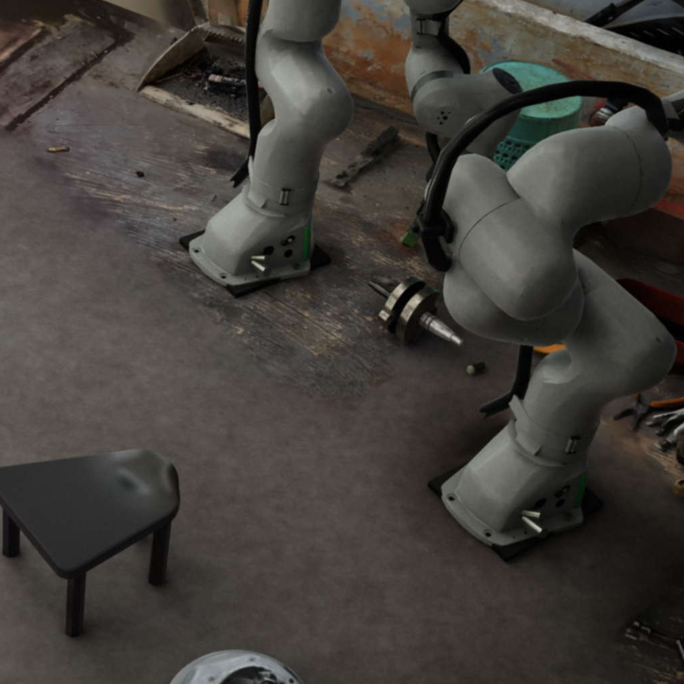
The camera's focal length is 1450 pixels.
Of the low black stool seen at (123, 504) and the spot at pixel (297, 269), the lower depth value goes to the low black stool seen at (123, 504).
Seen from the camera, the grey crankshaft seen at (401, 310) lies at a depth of 2.34 m.
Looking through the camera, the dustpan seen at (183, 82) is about 2.87 m away.
